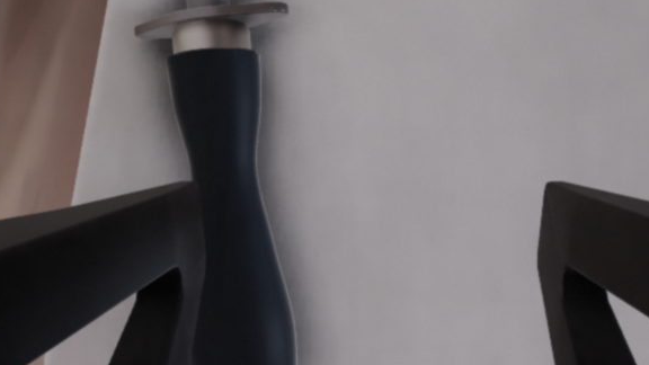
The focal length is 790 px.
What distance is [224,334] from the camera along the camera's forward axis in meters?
0.18

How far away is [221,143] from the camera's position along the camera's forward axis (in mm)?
184

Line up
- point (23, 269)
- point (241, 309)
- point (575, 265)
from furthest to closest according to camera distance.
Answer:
point (241, 309), point (575, 265), point (23, 269)

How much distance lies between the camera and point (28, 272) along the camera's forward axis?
63 mm

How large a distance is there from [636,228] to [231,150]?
121 mm

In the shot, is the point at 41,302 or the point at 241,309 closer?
the point at 41,302

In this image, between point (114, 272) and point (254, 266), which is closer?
point (114, 272)

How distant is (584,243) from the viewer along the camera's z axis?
0.09 m

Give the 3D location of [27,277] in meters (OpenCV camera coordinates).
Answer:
(-0.023, 0.007, 0.063)

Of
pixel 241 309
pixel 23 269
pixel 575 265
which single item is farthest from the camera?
pixel 241 309

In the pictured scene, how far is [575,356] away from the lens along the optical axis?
3.84 inches

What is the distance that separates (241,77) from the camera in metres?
0.18

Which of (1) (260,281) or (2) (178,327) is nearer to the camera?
(2) (178,327)

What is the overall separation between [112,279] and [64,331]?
0.01 meters

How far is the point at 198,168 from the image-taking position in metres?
0.19

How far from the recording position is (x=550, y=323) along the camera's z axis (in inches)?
4.30

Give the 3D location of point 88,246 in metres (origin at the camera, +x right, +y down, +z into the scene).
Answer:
(-0.022, 0.006, 0.074)

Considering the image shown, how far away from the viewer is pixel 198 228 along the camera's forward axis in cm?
11.5

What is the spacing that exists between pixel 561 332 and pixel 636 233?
0.099ft

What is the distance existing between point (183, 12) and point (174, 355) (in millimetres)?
103

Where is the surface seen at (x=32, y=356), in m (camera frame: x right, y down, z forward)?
(-0.023, 0.014, 0.064)

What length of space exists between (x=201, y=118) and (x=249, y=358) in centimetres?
5.6
